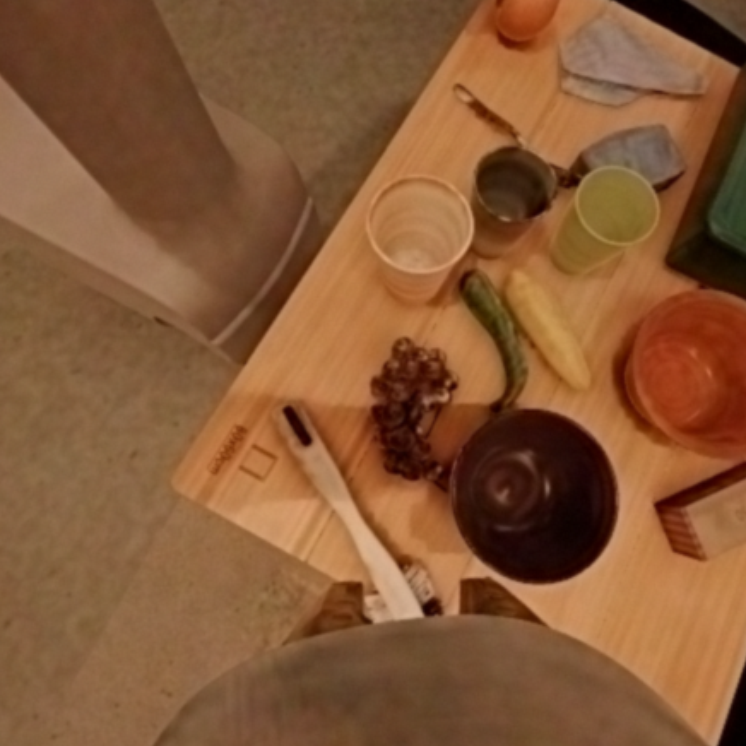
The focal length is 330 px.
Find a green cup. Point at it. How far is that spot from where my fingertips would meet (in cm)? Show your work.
Where the fingertips would meet: at (409, 579), depth ≈ 18.4 cm
Green cup: at (611, 195), depth ≈ 34.1 cm
Ahead = object depth - fingertip depth = 34.1 - 18.4 = 15.7 cm
Right of the fingertips ≈ 21.2 cm
Down from the fingertips ≈ -31.3 cm
Distance = √(ahead² + right² + down²) = √(15.7² + 21.2² + (-31.3)²) = 40.9 cm
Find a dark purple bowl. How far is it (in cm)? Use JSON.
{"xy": [550, 503], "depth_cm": 33.9}
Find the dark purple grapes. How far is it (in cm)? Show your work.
Pixel: (404, 411)
Edge pixels: (403, 477), (418, 347)
Span in pixels = √((418 - 403)² + (477 - 347)²) = 131 px
Actual span ≈ 13.1 cm
Distance = focal length × actual span / span in pixels = 330 × 13.1 / 131 = 33.0 cm
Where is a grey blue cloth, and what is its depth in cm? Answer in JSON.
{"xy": [615, 62], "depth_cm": 41.6}
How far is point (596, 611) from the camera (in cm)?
33.8
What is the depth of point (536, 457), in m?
0.345
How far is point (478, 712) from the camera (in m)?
0.039
